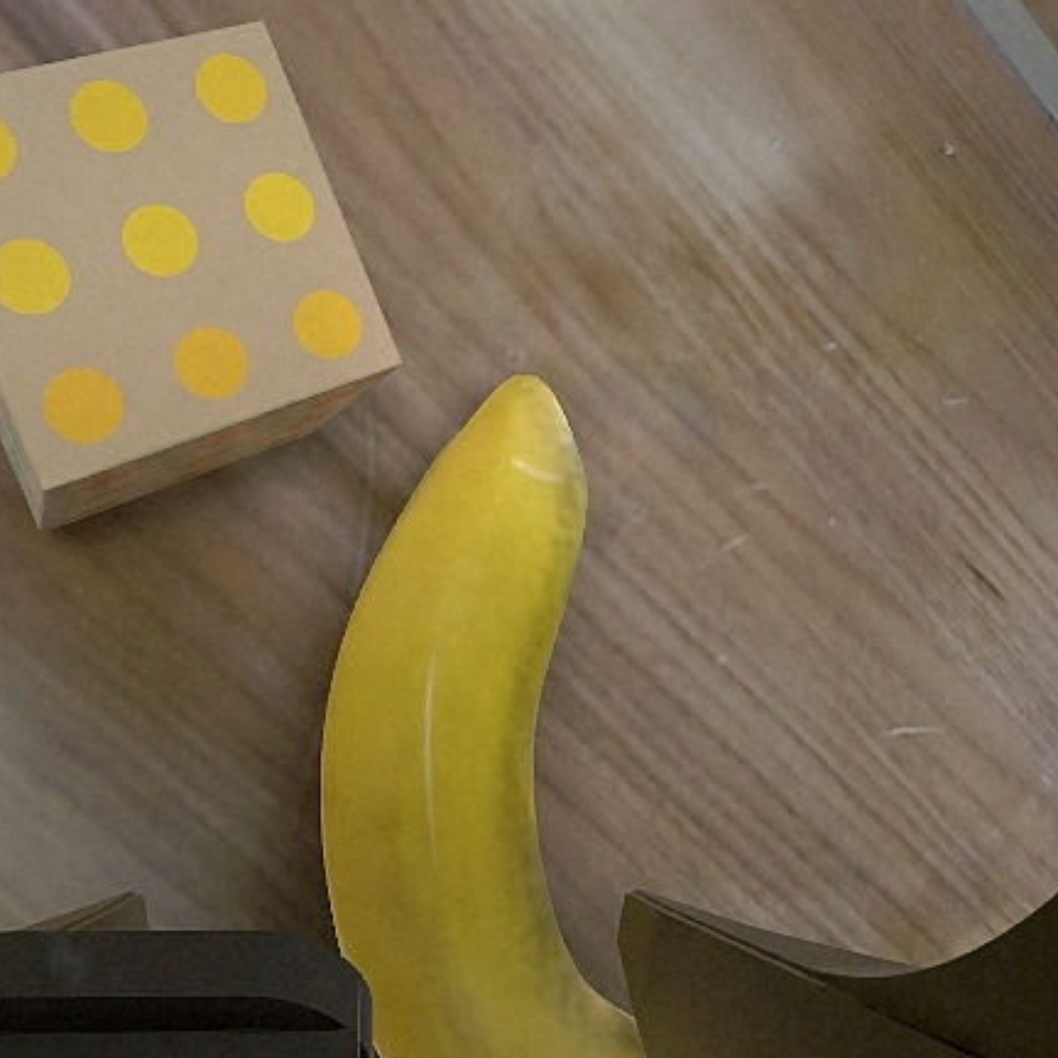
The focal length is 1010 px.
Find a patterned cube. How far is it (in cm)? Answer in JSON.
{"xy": [228, 319], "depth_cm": 14.5}
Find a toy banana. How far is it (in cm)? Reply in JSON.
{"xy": [427, 780], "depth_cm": 17.1}
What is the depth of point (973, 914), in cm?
25.5
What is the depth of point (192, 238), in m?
0.144
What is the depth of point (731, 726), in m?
0.235
